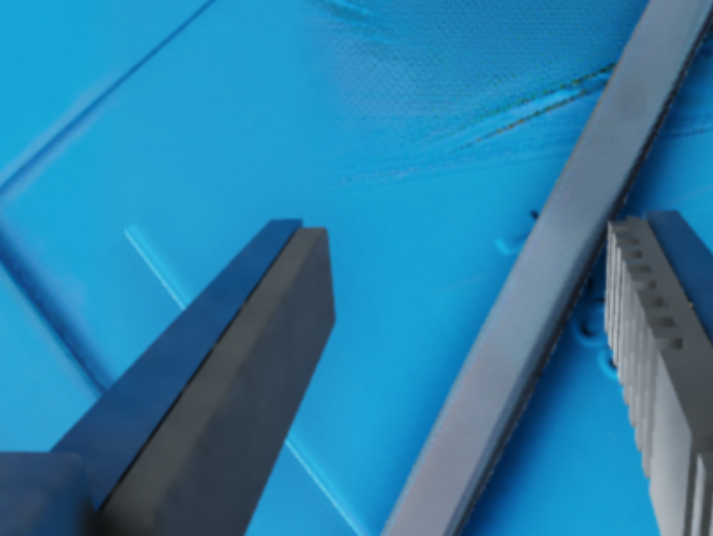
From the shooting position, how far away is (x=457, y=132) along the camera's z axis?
0.449 feet

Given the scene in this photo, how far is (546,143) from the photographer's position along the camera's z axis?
134 millimetres

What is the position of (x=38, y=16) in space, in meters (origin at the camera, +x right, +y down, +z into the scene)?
(-0.051, -0.041, 0.154)

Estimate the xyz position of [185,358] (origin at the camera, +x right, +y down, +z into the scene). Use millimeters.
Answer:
(-12, 7, 67)

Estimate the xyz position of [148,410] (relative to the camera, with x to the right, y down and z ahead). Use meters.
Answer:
(-0.013, 0.009, 0.059)

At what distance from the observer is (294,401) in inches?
3.18

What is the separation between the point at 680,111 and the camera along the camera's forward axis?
130 millimetres

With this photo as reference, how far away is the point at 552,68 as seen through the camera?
13.5 centimetres

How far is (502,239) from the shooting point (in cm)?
13.3

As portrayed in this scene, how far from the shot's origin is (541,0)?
137 millimetres

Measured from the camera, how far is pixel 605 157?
4.96 inches

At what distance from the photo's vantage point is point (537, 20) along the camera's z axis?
0.137 metres
